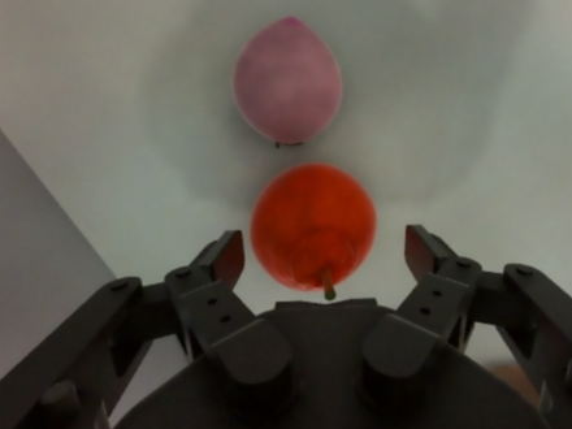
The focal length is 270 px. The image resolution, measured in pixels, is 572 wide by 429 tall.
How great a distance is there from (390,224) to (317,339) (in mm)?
161

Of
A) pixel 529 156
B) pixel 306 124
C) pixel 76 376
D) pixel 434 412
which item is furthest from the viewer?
pixel 529 156

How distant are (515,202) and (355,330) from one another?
0.206m

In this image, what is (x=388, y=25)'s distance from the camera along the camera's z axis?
164mm

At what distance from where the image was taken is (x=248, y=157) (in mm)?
209

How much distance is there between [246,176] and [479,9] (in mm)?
200

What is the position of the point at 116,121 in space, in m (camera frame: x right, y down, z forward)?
(-0.116, -0.069, 0.214)

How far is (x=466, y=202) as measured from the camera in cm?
19.6

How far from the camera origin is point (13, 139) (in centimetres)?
23.0

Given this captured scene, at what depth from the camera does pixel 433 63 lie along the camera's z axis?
0.547 ft

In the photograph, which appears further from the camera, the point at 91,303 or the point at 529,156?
the point at 529,156

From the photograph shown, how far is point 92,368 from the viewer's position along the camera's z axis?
83mm

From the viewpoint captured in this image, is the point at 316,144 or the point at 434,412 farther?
the point at 316,144

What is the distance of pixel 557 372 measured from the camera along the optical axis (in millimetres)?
60

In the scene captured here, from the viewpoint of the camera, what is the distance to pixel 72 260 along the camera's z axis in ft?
0.776

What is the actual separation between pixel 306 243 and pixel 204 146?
117 mm

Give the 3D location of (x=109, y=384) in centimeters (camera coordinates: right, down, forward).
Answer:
(-4.5, 4.5, 9.0)
